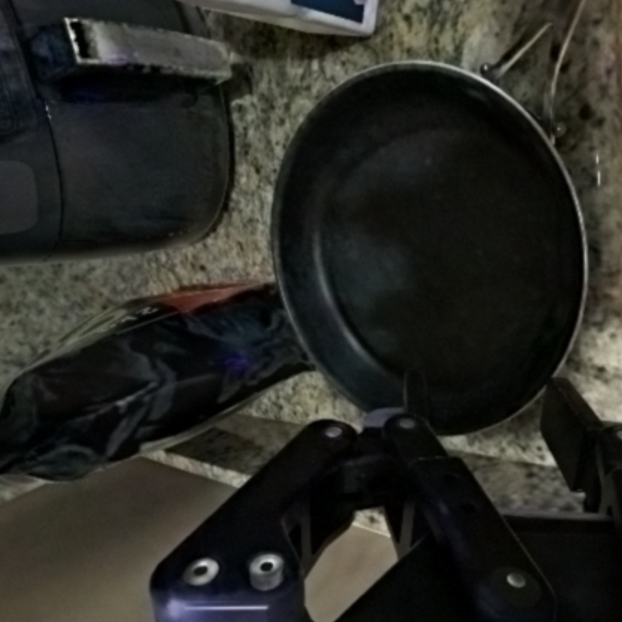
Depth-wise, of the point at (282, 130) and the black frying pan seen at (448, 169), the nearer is the black frying pan seen at (448, 169).
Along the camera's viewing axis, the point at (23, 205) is 40.9 centimetres out.
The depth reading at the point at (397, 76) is 33.0 centimetres.
